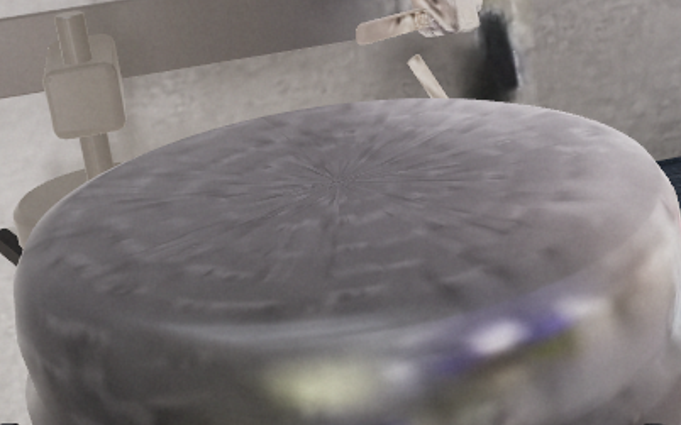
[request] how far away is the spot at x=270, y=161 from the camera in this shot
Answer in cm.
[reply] 22.0 centimetres
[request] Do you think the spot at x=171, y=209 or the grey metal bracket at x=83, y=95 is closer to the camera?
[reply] The spot at x=171, y=209
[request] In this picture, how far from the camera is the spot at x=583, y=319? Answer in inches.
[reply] 6.5 inches
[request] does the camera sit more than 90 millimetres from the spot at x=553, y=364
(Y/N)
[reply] Y
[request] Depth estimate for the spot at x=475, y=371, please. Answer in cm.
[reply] 15.9 centimetres
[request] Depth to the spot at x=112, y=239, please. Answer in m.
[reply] 0.194 metres
